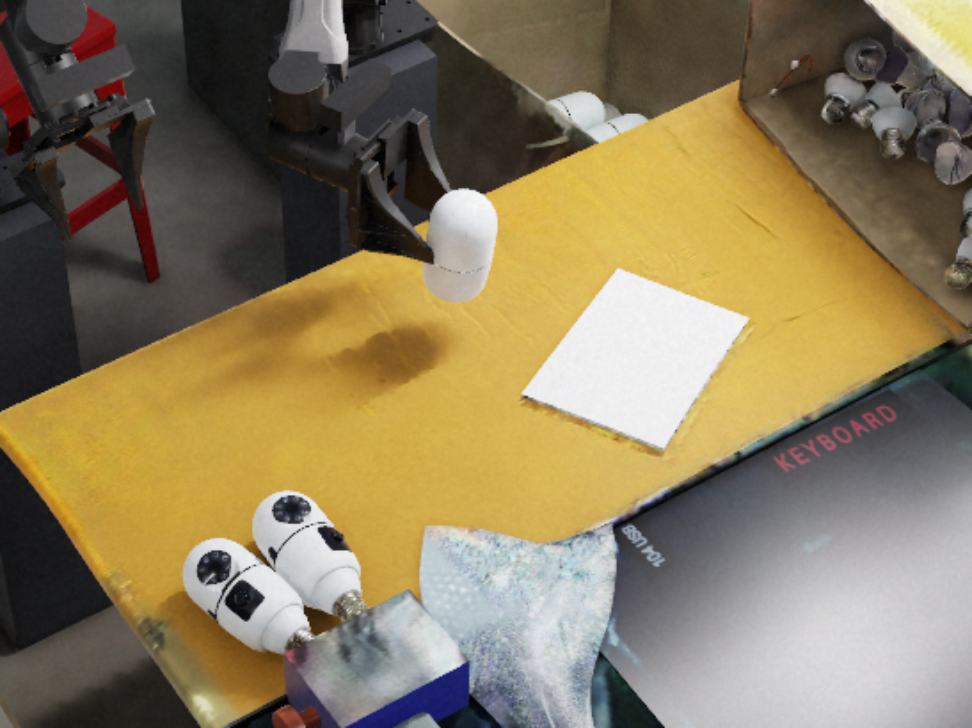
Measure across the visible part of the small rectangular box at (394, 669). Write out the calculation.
True span ~ 13.8 cm
Edges: (316, 710), (452, 639)
Span in the image = sqrt((452 - 316)**2 + (710 - 639)**2) = 153 px
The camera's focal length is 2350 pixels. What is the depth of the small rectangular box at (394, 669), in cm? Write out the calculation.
Depth = focal length * true span / span in the image = 2350 * 13.8 / 153 = 212.0 cm
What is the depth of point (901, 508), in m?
2.25
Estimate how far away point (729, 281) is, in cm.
246.4
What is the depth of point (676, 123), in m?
2.65
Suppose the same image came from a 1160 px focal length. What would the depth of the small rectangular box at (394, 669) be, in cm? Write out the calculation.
Depth = focal length * true span / span in the image = 1160 * 13.8 / 153 = 104.6 cm
